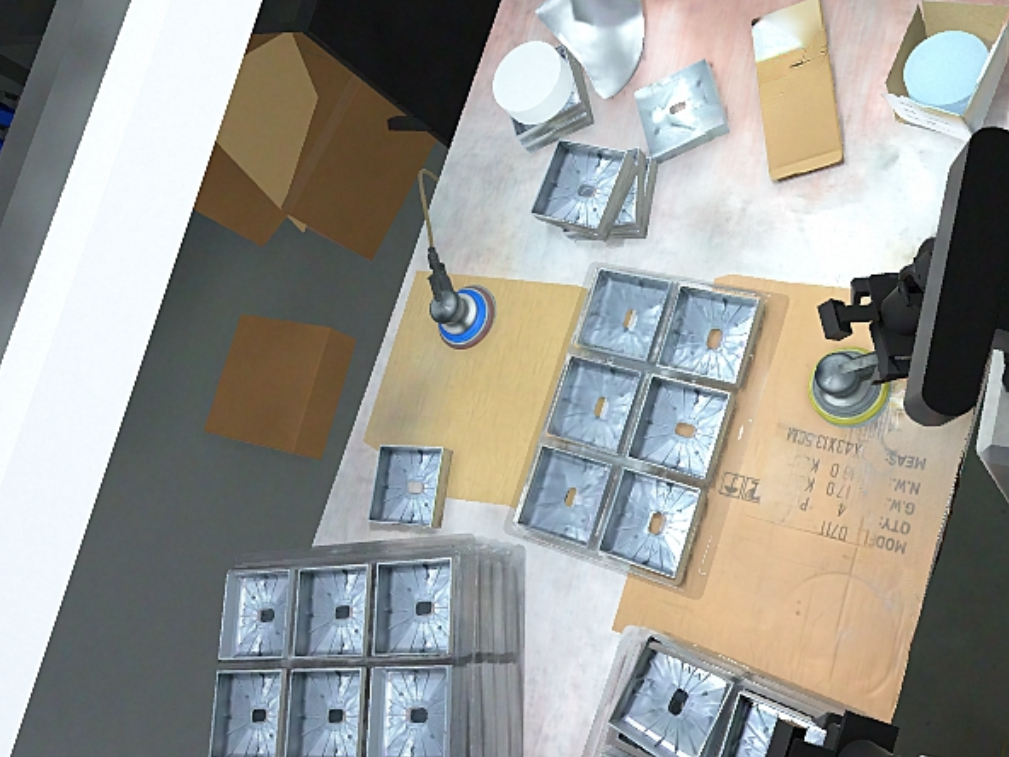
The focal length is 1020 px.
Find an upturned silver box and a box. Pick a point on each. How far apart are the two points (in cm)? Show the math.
Upturned silver box: at (663, 142), depth ≈ 165.5 cm
Box: at (554, 490), depth ≈ 159.1 cm
Offset across the image ≈ 58.5 cm
Depth offset = 165.5 − 159.1 = 6.4 cm
Total distance = √(offset across the image² + depth offset²) = √(58.5² + 6.4²) = 58.8 cm
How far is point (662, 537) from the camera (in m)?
1.490
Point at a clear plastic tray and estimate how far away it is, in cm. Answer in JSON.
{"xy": [517, 575], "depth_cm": 157.8}
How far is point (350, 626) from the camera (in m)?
1.523
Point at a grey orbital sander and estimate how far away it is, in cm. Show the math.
Location: (847, 399)
Edges: (830, 351), (866, 424)
Size in pixels = √((866 − 830)² + (424 − 351)²) = 81 px
True size ≈ 11.8 cm
Distance = focal length × true size / size in pixels = 1020 × 11.8 / 81 = 148.6 cm
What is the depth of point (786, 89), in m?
1.596
